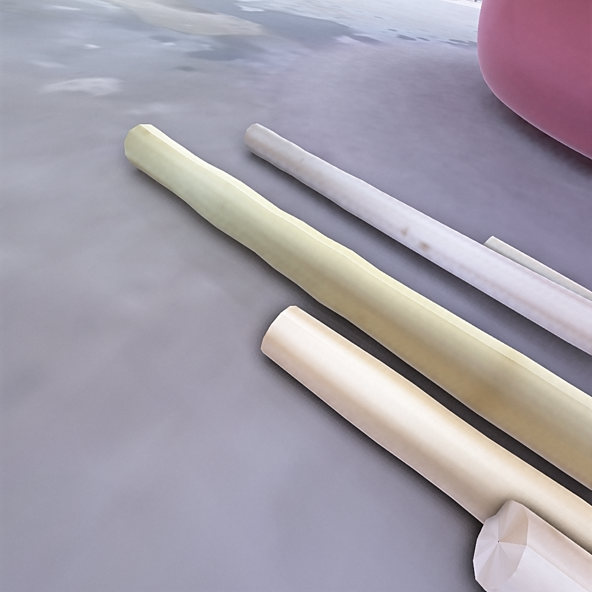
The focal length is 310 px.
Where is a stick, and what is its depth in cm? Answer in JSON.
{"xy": [459, 448], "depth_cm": 5.1}
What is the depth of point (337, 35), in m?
0.354
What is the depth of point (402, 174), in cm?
14.0
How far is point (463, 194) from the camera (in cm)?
13.5
